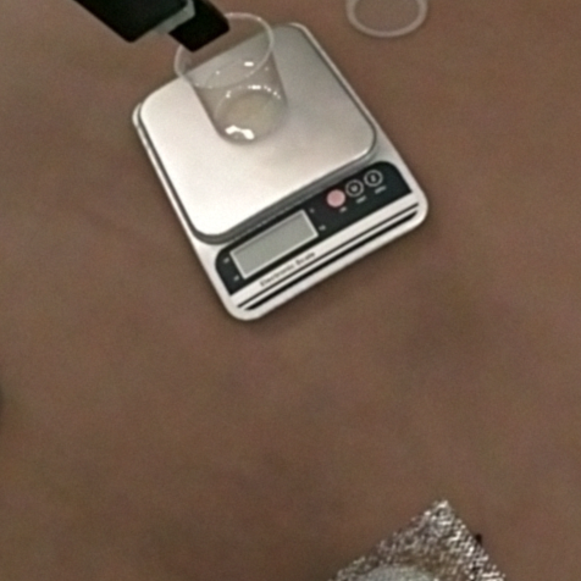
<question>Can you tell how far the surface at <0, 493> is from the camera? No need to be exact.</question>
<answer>Maybe 0.39 m.</answer>
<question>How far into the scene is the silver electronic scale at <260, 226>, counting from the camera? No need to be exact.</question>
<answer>Depth: 0.38 m.</answer>
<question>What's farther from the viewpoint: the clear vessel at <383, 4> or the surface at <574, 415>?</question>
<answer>The clear vessel at <383, 4> lies farther out.</answer>
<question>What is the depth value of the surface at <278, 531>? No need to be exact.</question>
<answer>Close to 0.35 m.</answer>
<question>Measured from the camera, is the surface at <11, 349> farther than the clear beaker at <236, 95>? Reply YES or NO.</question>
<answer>YES</answer>
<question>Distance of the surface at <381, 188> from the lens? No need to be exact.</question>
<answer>Close to 0.37 m.</answer>
